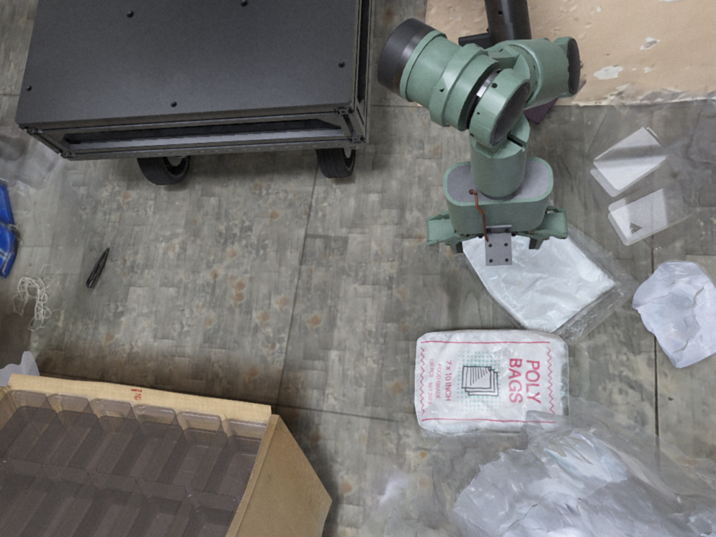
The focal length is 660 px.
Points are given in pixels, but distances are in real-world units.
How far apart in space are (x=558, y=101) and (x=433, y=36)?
2.703ft

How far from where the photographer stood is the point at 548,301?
1123 mm

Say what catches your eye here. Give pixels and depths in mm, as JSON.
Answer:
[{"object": "crumpled white sheet", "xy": [696, 321], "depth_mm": 988}, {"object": "clear plastic rectangle", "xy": [632, 161], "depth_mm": 1144}]

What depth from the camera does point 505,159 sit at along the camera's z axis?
0.515 m

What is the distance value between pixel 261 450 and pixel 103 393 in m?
0.308

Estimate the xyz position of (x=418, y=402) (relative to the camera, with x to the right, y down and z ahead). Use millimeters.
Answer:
(101, 226, 1114)

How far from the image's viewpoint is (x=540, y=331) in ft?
3.601

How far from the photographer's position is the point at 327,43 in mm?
943

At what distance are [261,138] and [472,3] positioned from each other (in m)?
0.577

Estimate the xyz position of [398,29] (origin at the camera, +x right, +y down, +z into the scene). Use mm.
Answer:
(30, -176, 486)

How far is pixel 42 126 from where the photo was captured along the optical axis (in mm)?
1022

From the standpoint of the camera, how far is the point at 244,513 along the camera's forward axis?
829mm

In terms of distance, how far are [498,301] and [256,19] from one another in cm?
59.7

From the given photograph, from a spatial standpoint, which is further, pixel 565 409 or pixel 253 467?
pixel 565 409

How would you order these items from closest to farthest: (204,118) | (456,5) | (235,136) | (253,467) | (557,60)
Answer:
1. (557,60)
2. (253,467)
3. (204,118)
4. (235,136)
5. (456,5)

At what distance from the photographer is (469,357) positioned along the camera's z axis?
1.109m

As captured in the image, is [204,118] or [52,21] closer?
[204,118]

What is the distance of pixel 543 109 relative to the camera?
121.9 cm
